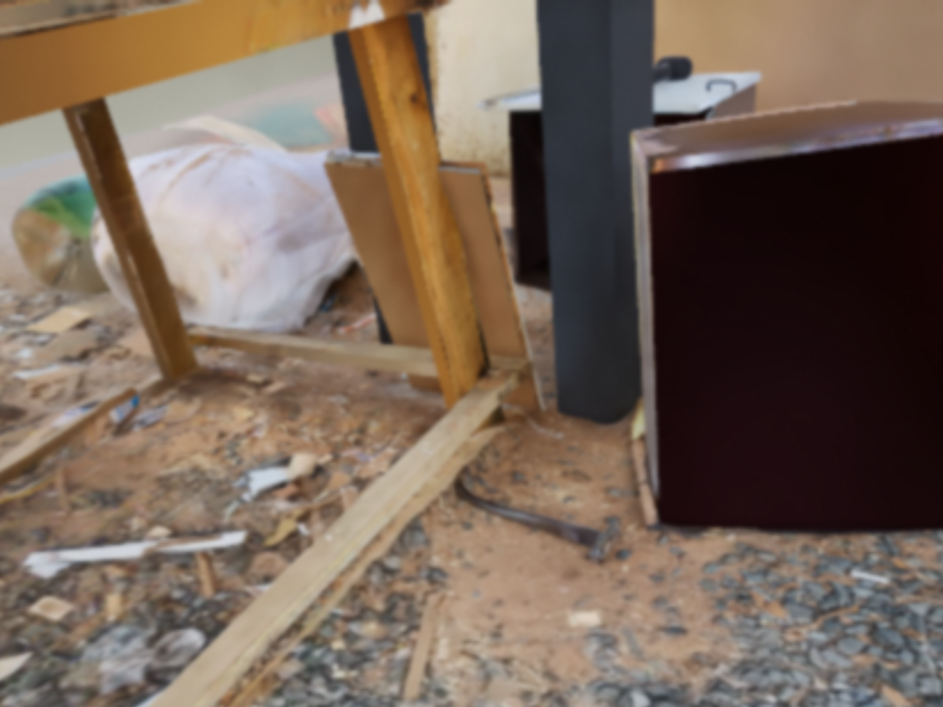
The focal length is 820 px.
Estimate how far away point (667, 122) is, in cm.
201.9
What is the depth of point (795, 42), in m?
2.11
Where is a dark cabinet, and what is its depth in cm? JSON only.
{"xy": [786, 416], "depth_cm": 119.8}
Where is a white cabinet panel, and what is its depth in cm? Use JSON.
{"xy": [708, 87], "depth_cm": 168.4}
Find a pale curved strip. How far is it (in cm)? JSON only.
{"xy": [238, 137], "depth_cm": 268.1}
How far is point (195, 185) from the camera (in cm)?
227.1
